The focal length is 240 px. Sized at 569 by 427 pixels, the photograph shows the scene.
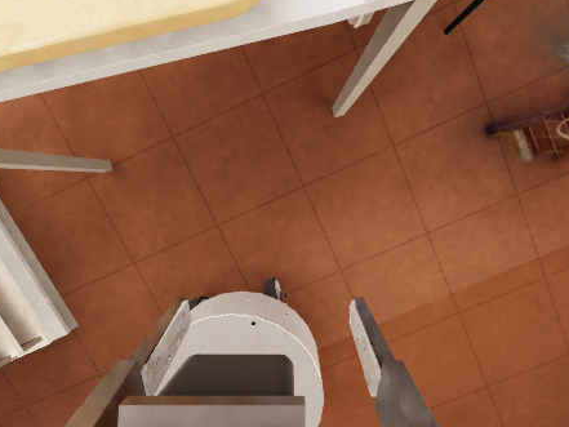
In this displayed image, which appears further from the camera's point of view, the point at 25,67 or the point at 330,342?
the point at 330,342

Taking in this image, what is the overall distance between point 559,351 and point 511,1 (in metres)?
1.498

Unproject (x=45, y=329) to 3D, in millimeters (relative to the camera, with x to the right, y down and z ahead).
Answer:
(-980, 479, 1031)

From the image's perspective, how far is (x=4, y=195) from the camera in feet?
3.392

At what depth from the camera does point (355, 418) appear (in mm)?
1131

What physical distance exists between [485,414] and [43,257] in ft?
6.987

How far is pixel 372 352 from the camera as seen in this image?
95 millimetres

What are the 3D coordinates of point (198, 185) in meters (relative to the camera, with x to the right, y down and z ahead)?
(-0.351, -0.118, 1.001)

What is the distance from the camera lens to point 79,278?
1075mm

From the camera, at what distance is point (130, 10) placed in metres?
0.189

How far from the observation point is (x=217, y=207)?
101.1cm

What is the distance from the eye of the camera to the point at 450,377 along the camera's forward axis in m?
1.087

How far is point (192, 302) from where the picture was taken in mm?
940

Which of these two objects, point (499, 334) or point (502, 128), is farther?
point (499, 334)

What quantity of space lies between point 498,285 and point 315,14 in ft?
4.287

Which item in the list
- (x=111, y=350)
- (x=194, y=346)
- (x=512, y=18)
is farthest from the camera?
(x=111, y=350)

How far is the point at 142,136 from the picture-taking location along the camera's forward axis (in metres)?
0.981

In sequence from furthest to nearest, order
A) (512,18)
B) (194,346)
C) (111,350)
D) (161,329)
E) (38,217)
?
(111,350)
(38,217)
(512,18)
(194,346)
(161,329)

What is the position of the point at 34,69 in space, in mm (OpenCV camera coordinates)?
(-268, -156, 266)

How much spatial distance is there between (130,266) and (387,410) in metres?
1.208

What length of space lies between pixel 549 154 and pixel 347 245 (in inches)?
35.44

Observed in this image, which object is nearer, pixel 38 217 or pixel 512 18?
pixel 512 18

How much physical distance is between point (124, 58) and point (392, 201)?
3.171 ft
